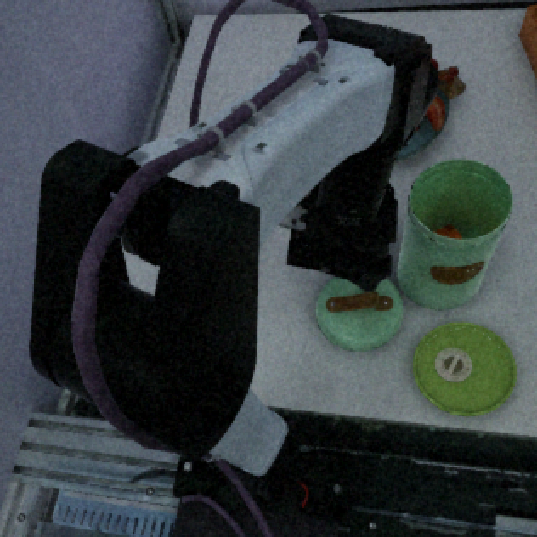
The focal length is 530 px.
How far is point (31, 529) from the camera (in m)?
0.640
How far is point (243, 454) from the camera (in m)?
0.405
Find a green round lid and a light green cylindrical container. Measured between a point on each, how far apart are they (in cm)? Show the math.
Green round lid: at (446, 371), depth ≈ 62.8 cm
Light green cylindrical container: at (461, 267), depth ≈ 57.6 cm
Gap in the image plane ≈ 11.6 cm
Depth gap = 62.8 - 57.6 = 5.2 cm
Distance = √(gap in the image plane² + depth gap²) = √(11.6² + 5.2²) = 12.7 cm
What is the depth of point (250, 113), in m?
0.242
